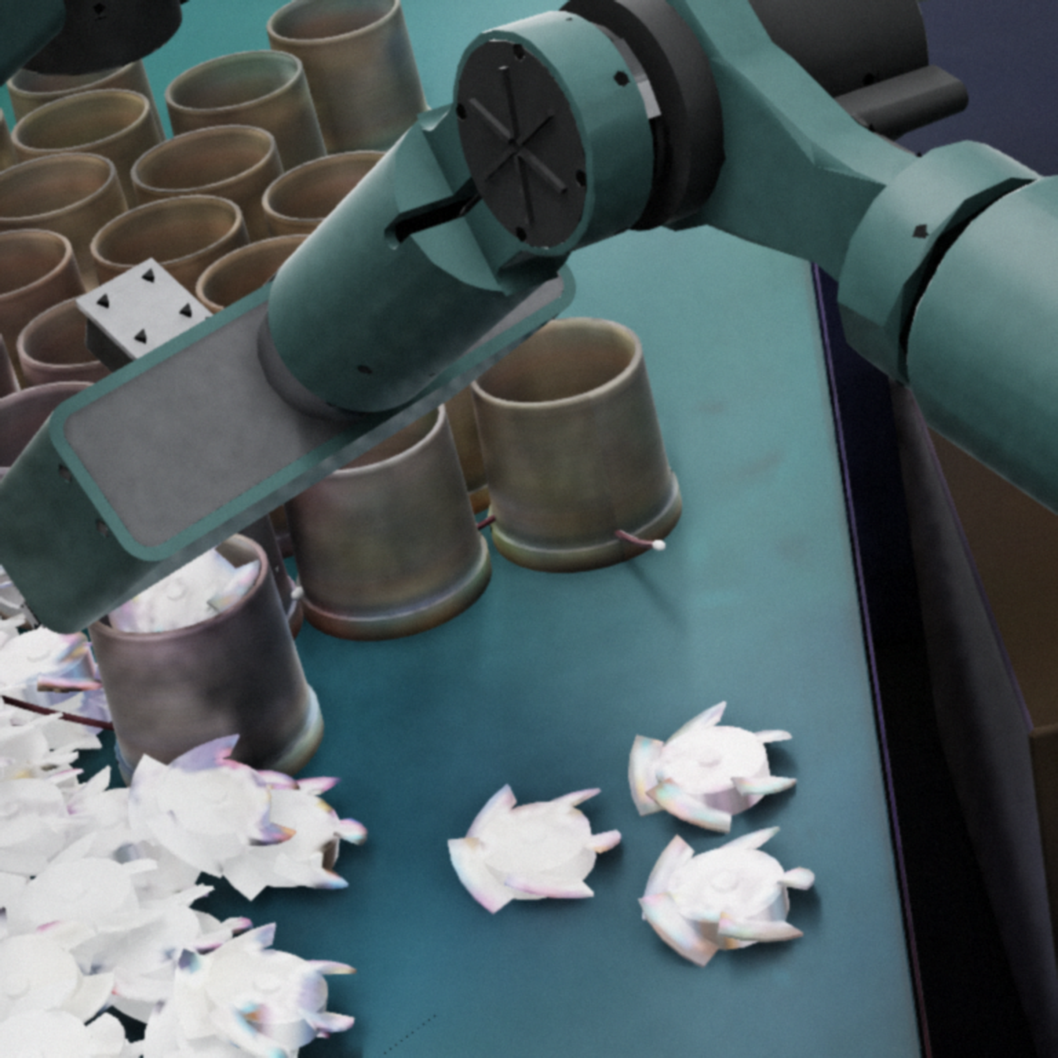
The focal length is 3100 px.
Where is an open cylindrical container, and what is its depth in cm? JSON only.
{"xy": [590, 407], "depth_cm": 97.7}
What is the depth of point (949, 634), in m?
1.910
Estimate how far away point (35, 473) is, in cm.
76.9
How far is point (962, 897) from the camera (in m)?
2.004
